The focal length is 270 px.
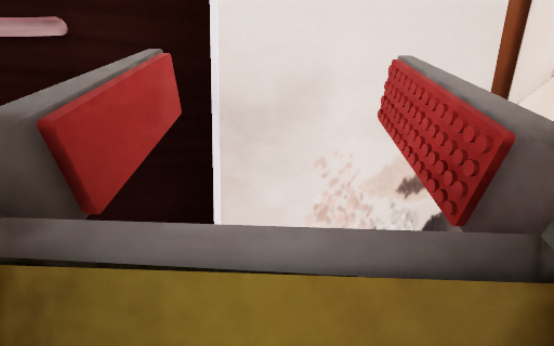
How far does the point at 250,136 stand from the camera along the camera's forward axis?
0.120 meters

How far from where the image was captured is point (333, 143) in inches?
5.61

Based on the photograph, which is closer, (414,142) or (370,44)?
(414,142)

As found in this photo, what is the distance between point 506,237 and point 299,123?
0.362 ft

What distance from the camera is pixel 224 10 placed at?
0.105 metres

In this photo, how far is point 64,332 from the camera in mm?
17

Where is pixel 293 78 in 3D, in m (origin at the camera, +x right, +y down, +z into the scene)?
(0.008, -0.044, 0.124)

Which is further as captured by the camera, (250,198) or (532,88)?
(532,88)

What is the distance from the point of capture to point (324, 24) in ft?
0.411

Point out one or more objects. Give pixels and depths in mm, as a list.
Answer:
- thin pinkish rod (23, 23): 123 mm

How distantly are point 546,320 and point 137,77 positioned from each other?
8.3 cm

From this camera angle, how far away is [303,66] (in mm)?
125

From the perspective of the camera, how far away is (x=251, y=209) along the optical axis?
0.128 m

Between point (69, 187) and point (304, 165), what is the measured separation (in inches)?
3.97

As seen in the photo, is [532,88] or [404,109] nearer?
[404,109]

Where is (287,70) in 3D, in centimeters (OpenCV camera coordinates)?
(0.5, -4.6, 12.2)

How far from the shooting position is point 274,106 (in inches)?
4.83

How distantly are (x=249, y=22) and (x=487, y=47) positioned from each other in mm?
176
